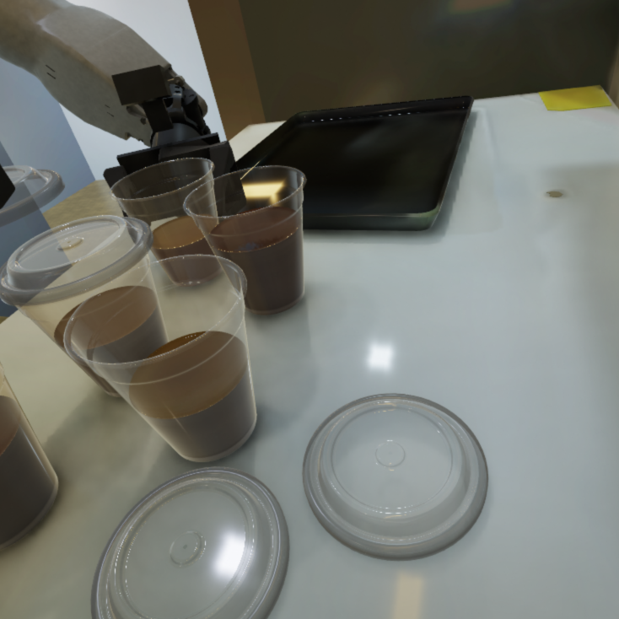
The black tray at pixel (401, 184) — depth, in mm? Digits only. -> 515
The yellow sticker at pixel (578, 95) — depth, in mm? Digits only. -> 663
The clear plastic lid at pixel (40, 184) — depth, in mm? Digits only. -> 254
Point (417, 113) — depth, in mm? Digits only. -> 729
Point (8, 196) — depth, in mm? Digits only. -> 232
